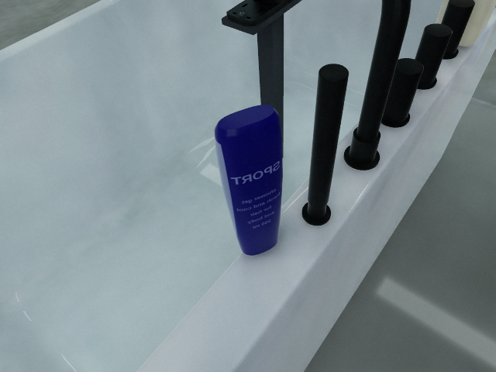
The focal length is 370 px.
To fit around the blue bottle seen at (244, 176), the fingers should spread 6 cm.
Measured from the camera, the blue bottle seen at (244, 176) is 30 cm away.
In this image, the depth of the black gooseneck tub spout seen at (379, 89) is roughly 39 cm.
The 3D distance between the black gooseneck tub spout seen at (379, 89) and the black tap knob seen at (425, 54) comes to 20 cm.
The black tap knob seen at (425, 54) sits 53 cm from the camera.
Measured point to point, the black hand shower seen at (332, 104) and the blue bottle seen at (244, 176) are 9 cm apart.
